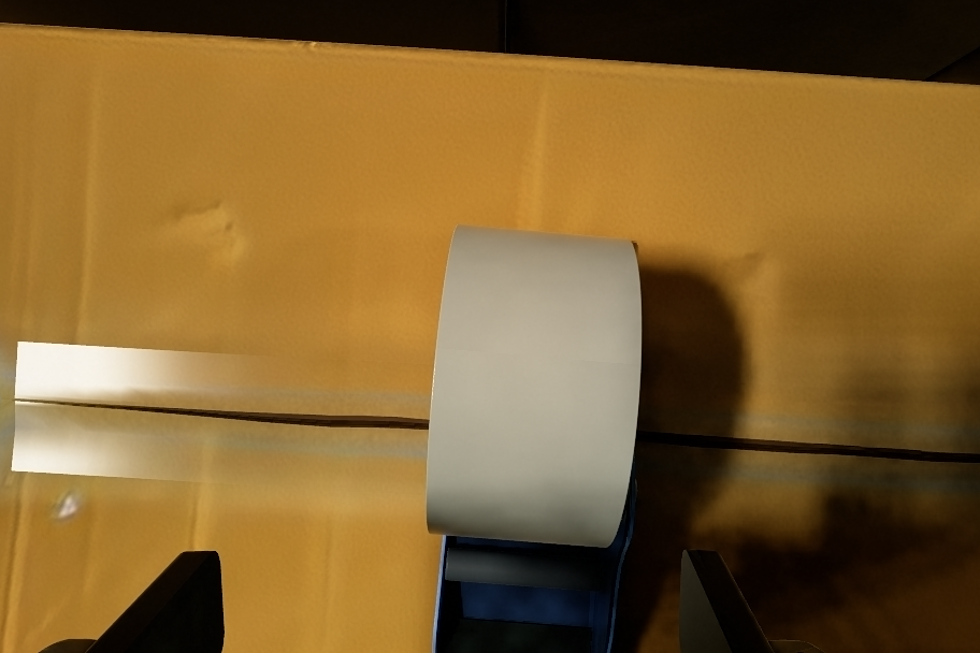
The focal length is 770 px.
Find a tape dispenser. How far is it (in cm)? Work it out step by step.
Location: (571, 499)
Endpoints: (428, 437), (634, 445)
Apparent span = sqrt((634 - 428)^2 + (445 - 437)^2) = 206 px
Real span ≈ 4.8 cm
Depth = focal length * real span / apparent span = 770 * 4.8 / 206 = 17.9 cm
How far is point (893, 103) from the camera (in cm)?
27.4
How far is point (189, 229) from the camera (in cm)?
27.0
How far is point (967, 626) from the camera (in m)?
0.271
